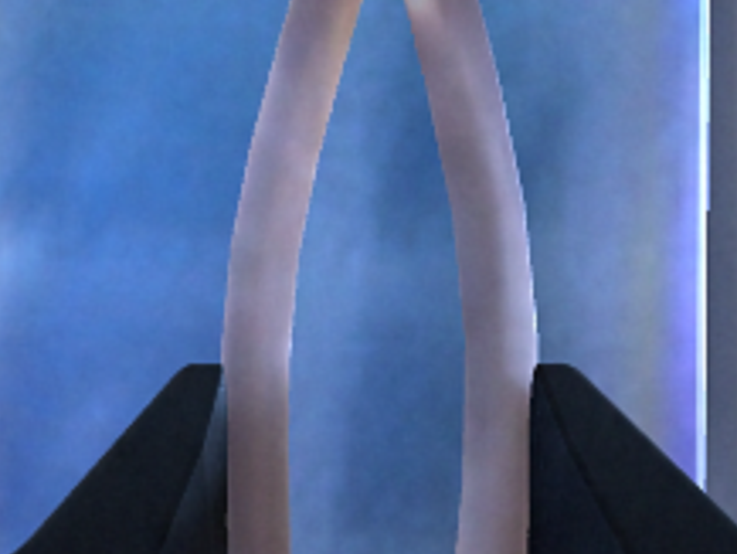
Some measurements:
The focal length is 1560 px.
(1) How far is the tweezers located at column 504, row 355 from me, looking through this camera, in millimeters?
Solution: Depth: 115 mm.
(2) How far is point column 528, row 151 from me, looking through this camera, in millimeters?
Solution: Depth: 163 mm.
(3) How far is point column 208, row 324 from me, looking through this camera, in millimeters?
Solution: Depth: 162 mm.
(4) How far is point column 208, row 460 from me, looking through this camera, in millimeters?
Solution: Depth: 100 mm.
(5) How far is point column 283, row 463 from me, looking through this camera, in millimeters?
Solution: Depth: 117 mm.
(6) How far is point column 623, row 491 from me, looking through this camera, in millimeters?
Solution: Depth: 88 mm.
